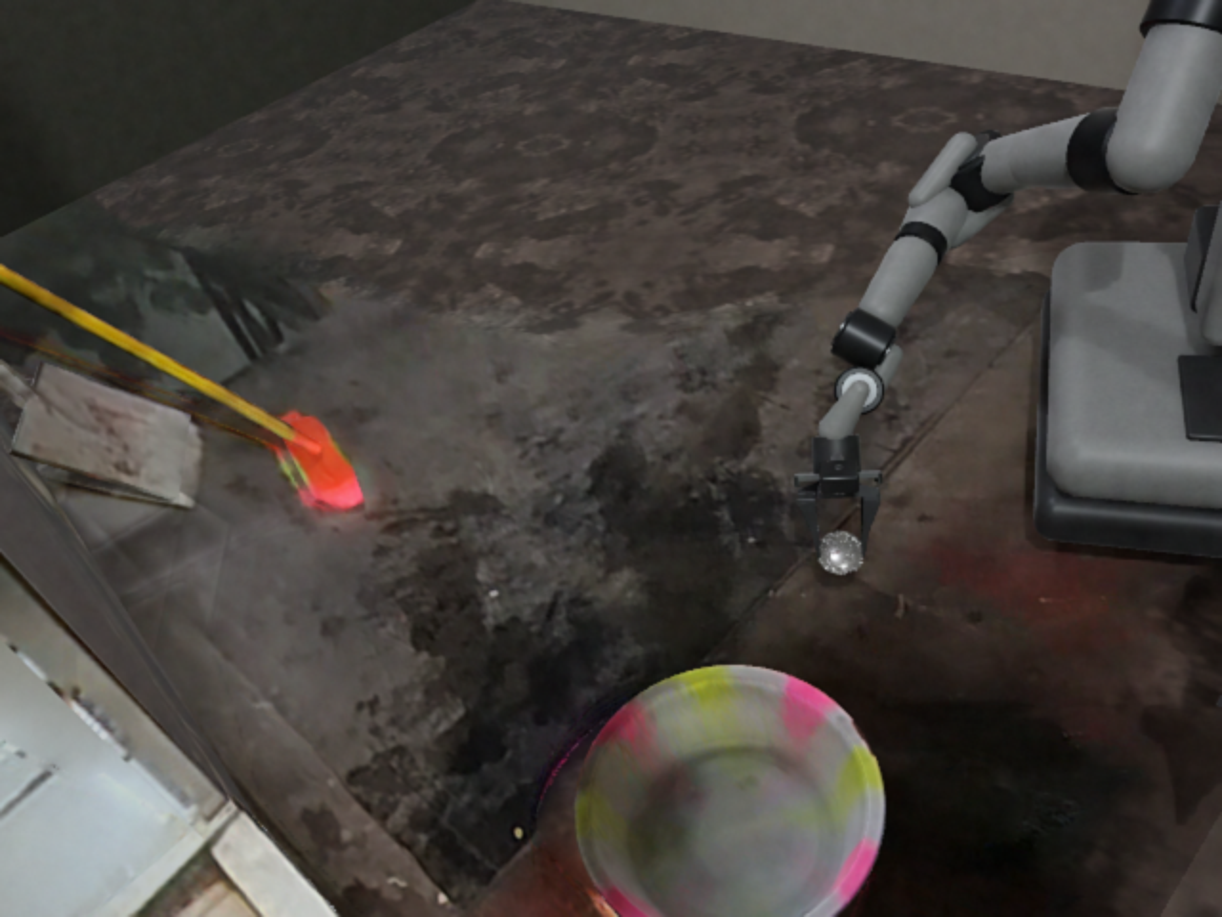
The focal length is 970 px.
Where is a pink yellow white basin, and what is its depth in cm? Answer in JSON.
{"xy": [684, 826], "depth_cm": 107.0}
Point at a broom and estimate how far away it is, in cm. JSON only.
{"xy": [308, 444], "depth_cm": 160.6}
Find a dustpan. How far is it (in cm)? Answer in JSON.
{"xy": [73, 419], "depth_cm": 164.2}
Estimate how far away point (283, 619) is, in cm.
143.6
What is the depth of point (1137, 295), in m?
1.279
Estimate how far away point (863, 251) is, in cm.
184.5
